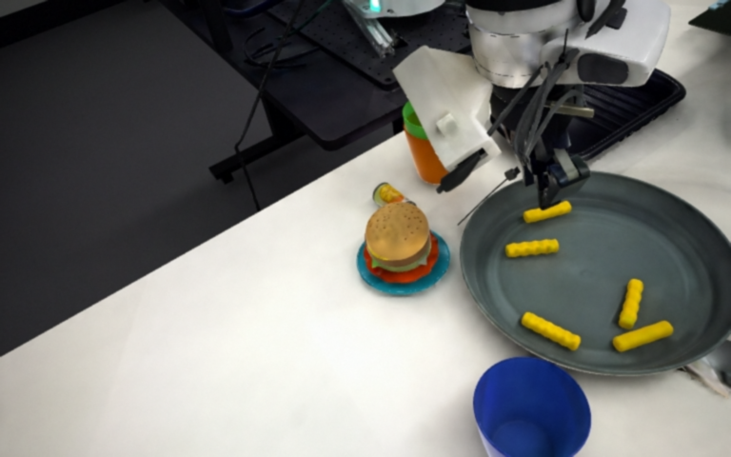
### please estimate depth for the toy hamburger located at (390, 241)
20 in.

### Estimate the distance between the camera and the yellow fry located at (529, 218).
22 in.

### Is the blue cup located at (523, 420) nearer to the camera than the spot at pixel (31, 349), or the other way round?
The blue cup located at (523, 420).

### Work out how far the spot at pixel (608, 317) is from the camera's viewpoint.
18 in.

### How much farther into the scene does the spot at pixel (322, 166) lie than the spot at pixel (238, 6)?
32 in.

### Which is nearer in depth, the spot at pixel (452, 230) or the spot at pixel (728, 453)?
The spot at pixel (728, 453).

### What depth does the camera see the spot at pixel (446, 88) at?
15 in.

